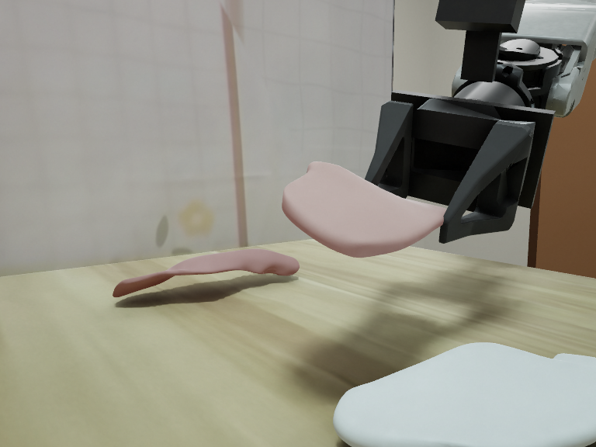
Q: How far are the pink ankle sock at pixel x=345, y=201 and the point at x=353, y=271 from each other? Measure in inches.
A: about 10.0 inches
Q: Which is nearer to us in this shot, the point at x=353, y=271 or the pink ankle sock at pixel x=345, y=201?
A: the pink ankle sock at pixel x=345, y=201
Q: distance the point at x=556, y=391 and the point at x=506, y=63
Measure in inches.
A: about 9.9 inches
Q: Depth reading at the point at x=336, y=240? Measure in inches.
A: about 6.9 inches
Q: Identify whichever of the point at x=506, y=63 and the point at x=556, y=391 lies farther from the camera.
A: the point at x=506, y=63
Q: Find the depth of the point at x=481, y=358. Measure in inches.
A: about 7.9 inches
